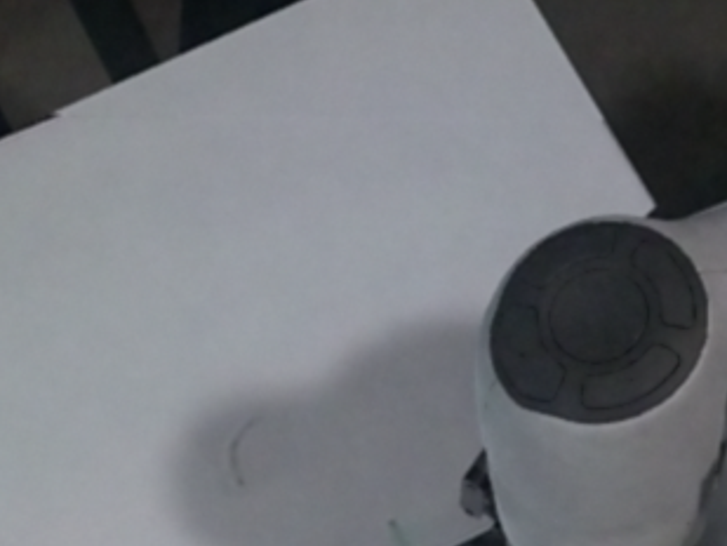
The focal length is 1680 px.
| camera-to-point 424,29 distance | 106.5 cm. |
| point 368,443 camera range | 95.0 cm. |
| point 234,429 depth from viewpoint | 96.6 cm. |
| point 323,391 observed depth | 96.8 cm. |
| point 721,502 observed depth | 90.6 cm. |
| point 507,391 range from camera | 53.9 cm. |
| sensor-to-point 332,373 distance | 97.2 cm. |
